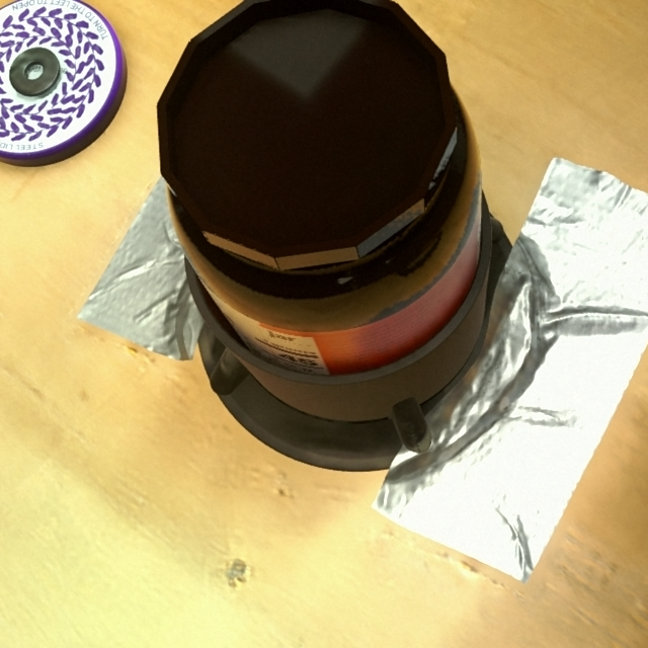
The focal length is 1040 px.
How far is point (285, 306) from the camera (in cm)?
22.0
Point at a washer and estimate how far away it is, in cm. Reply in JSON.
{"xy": [19, 86], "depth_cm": 37.1}
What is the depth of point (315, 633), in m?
0.308
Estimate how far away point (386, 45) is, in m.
0.215
